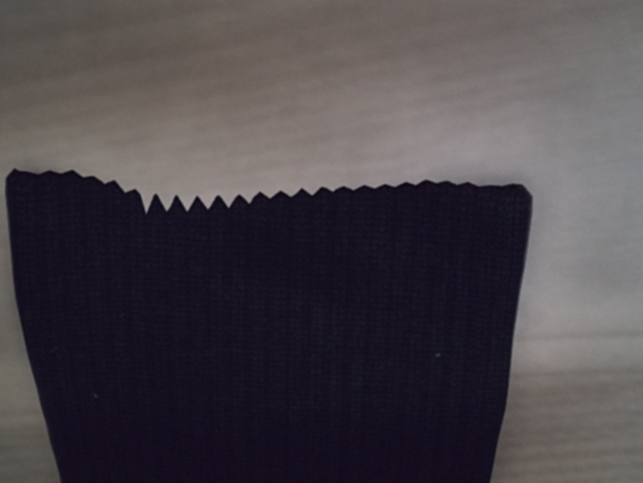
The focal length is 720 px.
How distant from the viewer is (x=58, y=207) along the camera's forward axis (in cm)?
10.1

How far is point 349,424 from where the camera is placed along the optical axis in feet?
0.375

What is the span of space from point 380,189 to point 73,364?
0.179 feet

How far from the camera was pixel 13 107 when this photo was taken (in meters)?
0.097

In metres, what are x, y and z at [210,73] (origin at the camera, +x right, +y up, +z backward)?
(-0.015, 0.022, -0.096)

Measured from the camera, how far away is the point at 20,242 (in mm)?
101

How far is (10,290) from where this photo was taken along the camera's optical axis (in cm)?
10.9

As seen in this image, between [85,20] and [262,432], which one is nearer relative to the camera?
[85,20]

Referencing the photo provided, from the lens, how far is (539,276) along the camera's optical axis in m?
0.111

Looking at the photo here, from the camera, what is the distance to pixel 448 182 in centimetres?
10.3

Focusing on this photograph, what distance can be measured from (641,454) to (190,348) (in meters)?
0.079

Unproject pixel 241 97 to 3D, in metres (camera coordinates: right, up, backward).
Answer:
(-0.011, 0.020, -0.098)

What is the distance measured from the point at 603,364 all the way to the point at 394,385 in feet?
0.114

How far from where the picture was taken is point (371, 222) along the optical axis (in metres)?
0.104
